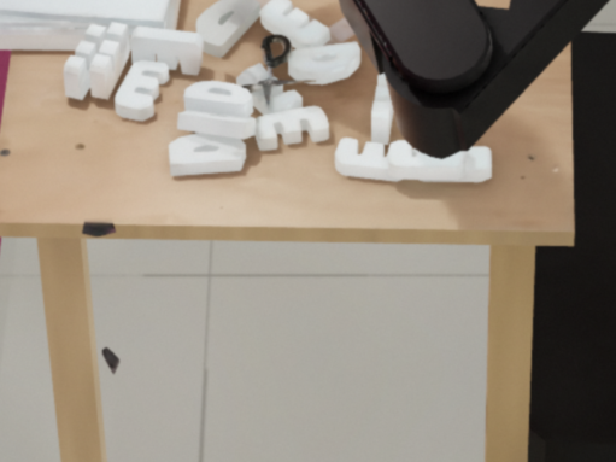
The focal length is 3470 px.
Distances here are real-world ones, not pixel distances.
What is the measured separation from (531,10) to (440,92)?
0.347ft

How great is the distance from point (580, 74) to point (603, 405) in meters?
0.49

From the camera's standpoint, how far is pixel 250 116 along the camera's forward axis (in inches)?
122.69

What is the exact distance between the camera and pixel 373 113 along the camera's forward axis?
3.09 m

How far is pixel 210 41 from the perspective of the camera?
319.7 centimetres

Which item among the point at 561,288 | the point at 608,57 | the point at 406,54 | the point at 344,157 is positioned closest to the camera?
the point at 406,54

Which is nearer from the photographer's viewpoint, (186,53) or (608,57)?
(186,53)

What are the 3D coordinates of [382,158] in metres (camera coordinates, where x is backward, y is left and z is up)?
(-3.083, -0.066, 0.064)

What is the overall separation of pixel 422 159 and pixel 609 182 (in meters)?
0.66

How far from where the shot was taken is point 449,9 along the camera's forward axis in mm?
2828

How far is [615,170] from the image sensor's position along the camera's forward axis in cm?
369.1

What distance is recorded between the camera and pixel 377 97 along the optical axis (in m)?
3.11

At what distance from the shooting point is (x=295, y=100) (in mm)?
3138

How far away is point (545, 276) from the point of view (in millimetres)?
3583

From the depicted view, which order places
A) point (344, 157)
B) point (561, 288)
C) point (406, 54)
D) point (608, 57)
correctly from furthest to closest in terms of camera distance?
point (608, 57), point (561, 288), point (344, 157), point (406, 54)

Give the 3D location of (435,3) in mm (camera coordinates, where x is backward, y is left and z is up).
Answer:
(-2833, -104, 186)

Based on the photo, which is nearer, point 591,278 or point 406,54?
point 406,54

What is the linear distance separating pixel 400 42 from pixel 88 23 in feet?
1.52

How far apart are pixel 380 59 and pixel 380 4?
7.0 centimetres

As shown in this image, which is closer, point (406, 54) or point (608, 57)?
point (406, 54)

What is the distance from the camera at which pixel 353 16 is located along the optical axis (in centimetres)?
289.5

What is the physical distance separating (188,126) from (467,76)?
389 mm

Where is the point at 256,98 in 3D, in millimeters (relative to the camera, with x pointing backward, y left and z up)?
(-3142, 47, 120)
